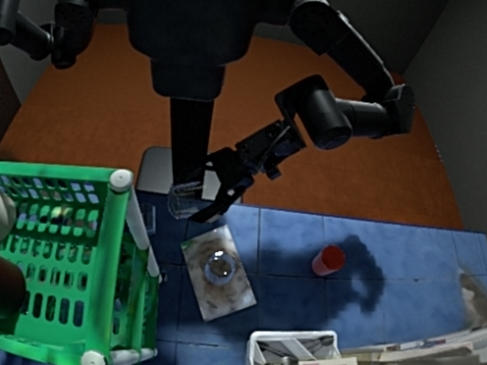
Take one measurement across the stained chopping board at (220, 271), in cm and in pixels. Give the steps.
Physical size: about 13.8 cm
Edges: (192, 282), (241, 264)
Size in pixels = sqrt((241 - 192)^2 + (282 - 264)^2) = 52 px
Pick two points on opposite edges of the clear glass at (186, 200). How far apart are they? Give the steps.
Physical size: about 9.4 cm
Edges: (167, 204), (209, 196)
Size in pixels = sqrt((209 - 167)^2 + (204 - 196)^2) = 43 px
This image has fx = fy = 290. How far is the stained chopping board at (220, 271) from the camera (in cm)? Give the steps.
Depth = focal length * physical size / size in pixels = 290 * 13.8 / 52 = 77.0 cm
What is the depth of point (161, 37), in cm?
50.0
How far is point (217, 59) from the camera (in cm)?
55.4
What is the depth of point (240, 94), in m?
2.39
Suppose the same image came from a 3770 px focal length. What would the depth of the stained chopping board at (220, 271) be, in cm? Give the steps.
Depth = focal length * physical size / size in pixels = 3770 * 13.8 / 52 = 1000.5 cm
